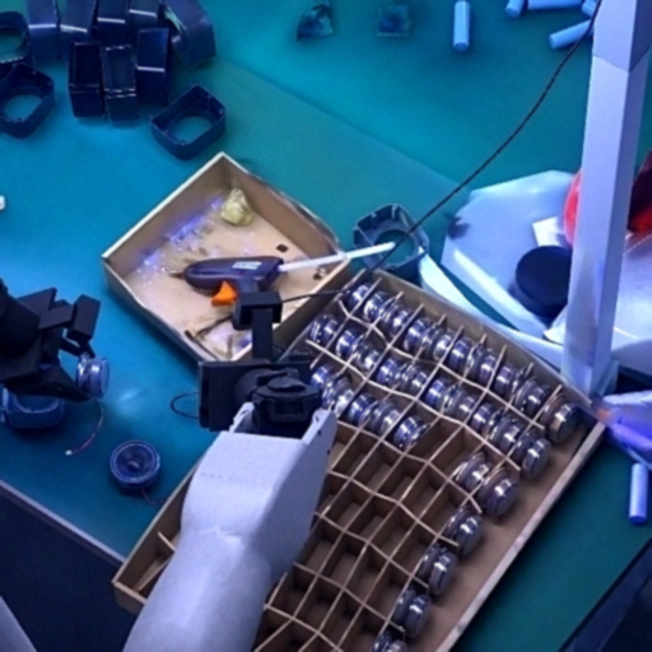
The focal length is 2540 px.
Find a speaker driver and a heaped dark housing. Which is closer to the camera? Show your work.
Speaker driver: pixel (91, 377), depth: about 270.3 cm
Heaped dark housing: pixel (157, 54), depth: about 297.9 cm
Compare the depths: 270.3 < 297.9
Closer: speaker driver
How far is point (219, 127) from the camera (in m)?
2.97
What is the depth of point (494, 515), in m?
2.69
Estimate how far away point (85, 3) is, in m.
3.02
